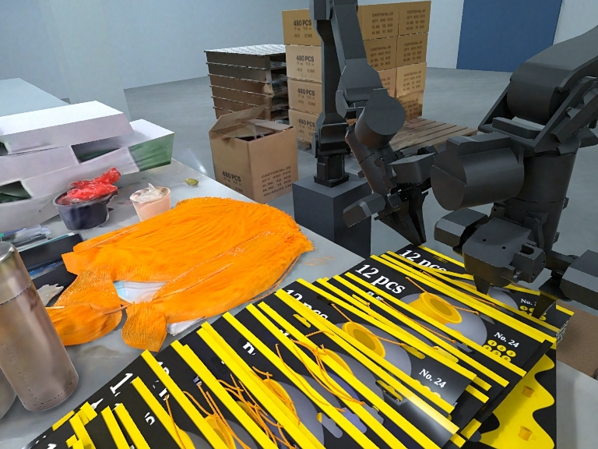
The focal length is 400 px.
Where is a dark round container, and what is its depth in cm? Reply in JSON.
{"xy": [75, 221], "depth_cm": 81.1}
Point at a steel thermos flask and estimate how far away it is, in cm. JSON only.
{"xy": [36, 378], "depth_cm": 42.1}
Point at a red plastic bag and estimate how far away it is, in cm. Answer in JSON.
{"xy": [77, 196], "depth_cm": 80.7}
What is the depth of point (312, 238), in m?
0.742
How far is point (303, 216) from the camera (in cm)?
100.8
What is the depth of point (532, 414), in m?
0.359
